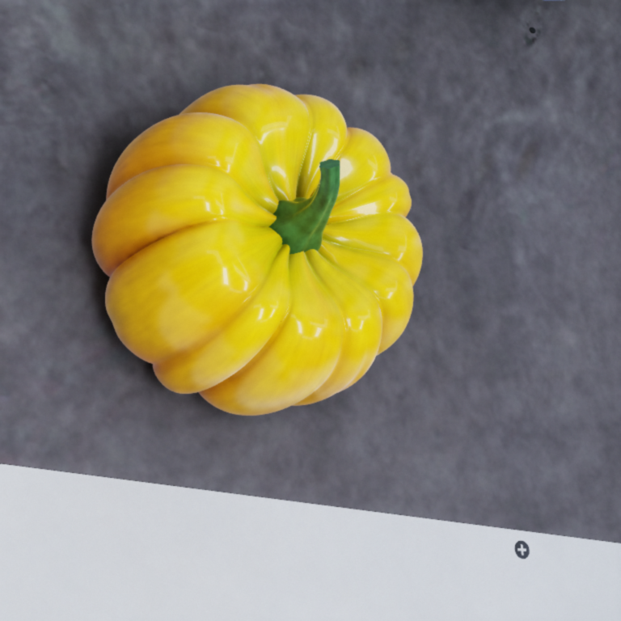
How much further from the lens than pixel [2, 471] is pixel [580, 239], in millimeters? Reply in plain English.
Pixel [580, 239] is farther from the camera than pixel [2, 471] by 120mm.
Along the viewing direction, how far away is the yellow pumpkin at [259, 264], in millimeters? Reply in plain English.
The yellow pumpkin at [259, 264] is at a depth of 435mm.
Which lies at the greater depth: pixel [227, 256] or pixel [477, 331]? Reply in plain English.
Of pixel [227, 256] and pixel [477, 331], the camera is farther from pixel [477, 331].
